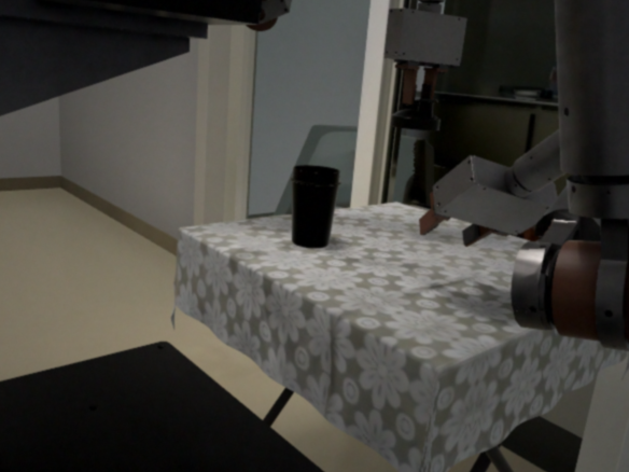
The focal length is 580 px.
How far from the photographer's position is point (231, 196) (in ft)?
7.854

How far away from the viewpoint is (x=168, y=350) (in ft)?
3.209

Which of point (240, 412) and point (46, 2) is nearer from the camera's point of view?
point (46, 2)

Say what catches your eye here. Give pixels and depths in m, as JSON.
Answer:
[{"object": "black lid", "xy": [420, 109], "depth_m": 1.045}, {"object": "black cup", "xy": [311, 218], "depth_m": 0.995}]

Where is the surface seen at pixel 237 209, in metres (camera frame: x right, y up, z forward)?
(-0.314, 0.108, 2.390)

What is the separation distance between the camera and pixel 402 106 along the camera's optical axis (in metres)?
1.080

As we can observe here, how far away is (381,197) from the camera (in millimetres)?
1828

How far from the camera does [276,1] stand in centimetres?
93.7

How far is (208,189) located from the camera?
238.1 cm

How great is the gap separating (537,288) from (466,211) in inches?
15.23

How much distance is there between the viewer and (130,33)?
1.794ft

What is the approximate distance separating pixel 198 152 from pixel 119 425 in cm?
171.5

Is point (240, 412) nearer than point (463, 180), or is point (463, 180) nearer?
point (463, 180)

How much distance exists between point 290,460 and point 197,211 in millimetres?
1804

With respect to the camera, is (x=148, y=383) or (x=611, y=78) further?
(x=148, y=383)

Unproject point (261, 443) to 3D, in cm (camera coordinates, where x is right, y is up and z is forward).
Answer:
(-6.9, -26.7, 75.7)

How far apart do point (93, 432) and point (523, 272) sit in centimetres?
59.3

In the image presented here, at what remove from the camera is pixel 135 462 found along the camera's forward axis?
0.702m
